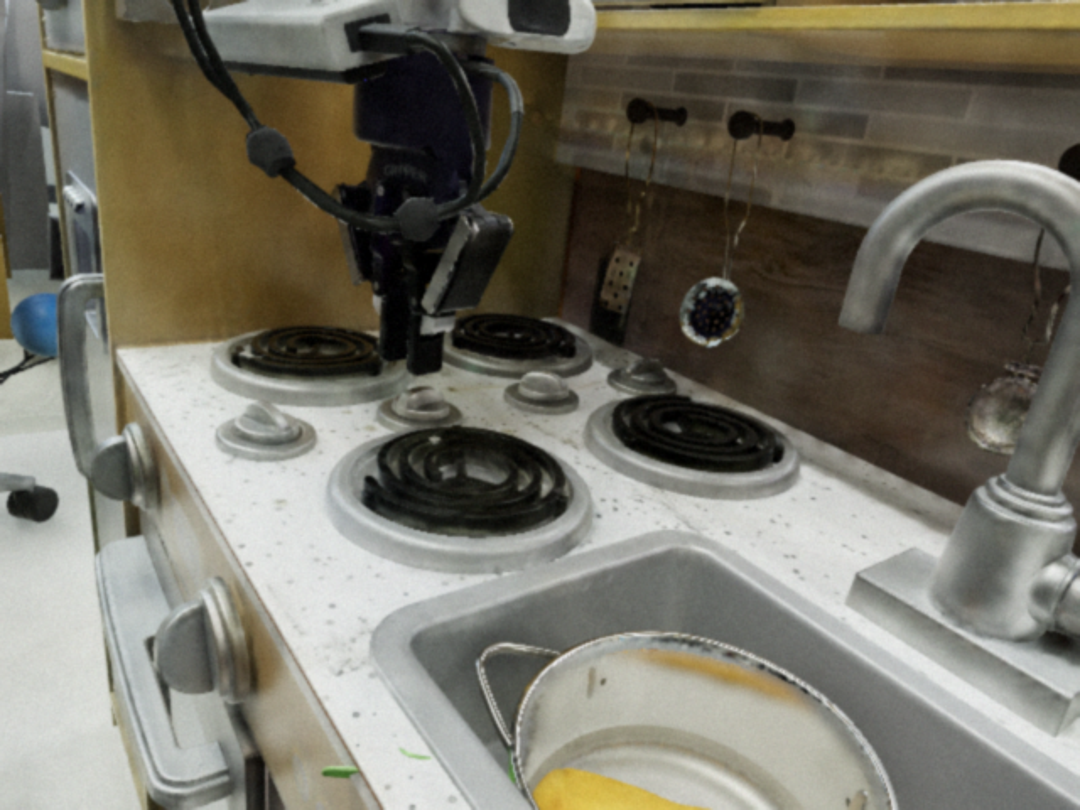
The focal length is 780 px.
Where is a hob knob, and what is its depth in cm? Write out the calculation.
Location: (422, 404)
Edges: (393, 403), (447, 403)
Size in pixels = 447 − 393 = 54 px
Physical size ≈ 3.5 cm
Distance = focal length × physical size / size in pixels = 780 × 3.5 / 54 = 50.6 cm
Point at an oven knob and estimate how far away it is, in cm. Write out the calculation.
Location: (184, 670)
Edges: (180, 606), (198, 693)
Size in pixels = √((198 − 180)² + (693 − 606)²) = 89 px
Physical size ≈ 4.0 cm
Distance = focal length × physical size / size in pixels = 780 × 4.0 / 89 = 35.1 cm
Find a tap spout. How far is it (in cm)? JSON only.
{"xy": [1035, 201], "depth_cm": 28.5}
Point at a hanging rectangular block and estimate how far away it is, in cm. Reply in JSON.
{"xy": [623, 299], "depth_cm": 59.3}
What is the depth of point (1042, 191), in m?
0.283
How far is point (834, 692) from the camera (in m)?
0.325
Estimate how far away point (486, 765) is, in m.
0.242
